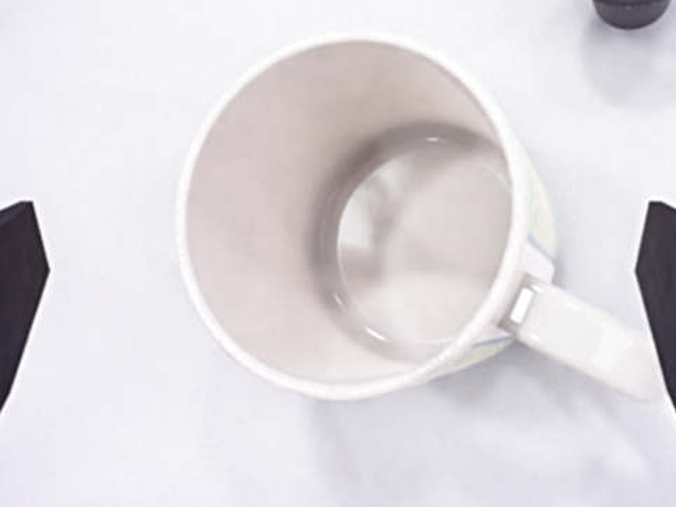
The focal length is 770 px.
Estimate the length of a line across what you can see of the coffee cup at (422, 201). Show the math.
Real size ≈ 7.1 cm
Endpoints: (419, 383), (425, 42)
Size in pixels = √((425 − 419)² + (383 − 42)²) = 341 px
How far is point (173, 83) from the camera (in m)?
0.29
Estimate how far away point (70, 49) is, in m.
0.30
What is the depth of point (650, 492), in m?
0.21
